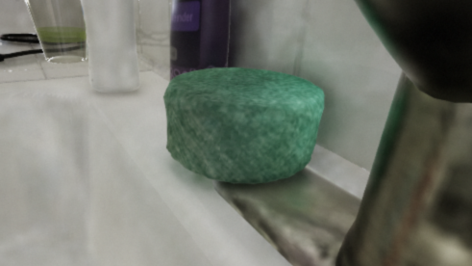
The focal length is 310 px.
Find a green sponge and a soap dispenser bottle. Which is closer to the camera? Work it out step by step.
Green sponge: at (218, 113), depth ≈ 15.5 cm
Soap dispenser bottle: at (114, 68), depth ≈ 32.7 cm
Depths: 15.5 < 32.7
Answer: green sponge
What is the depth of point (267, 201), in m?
0.160
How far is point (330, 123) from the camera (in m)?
0.207
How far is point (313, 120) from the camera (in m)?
0.172
